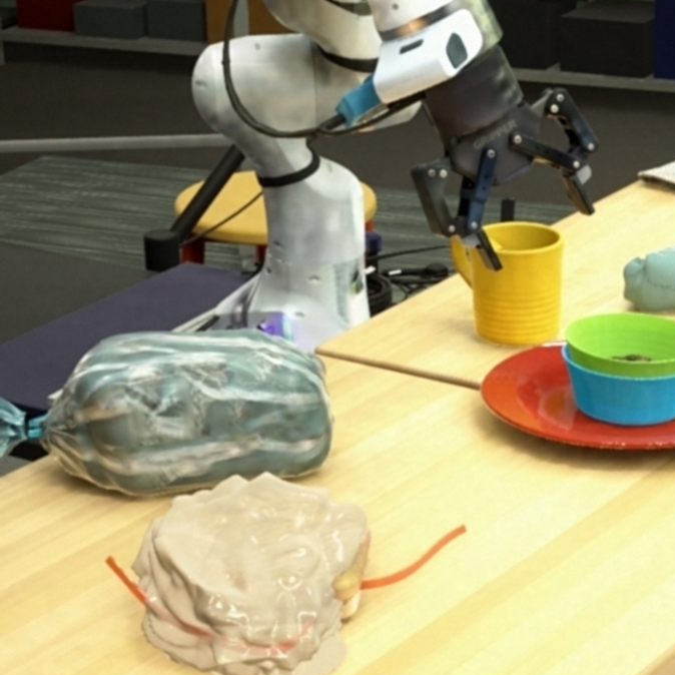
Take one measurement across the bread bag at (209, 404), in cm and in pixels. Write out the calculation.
Physical size ≈ 24.0 cm
Endpoints: (33, 428), (327, 389)
Size in the image = √((327 - 33)² + (428 - 389)²) = 297 px
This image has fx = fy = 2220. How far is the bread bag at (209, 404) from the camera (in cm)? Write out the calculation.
Depth = focal length · physical size / size in the image = 2220 · 24.0 / 297 = 179.4 cm
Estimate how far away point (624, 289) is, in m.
2.15
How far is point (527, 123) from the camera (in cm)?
177.1
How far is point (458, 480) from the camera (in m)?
1.77
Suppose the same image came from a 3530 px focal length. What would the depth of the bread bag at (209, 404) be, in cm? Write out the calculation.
Depth = focal length · physical size / size in the image = 3530 · 24.0 / 297 = 285.3 cm
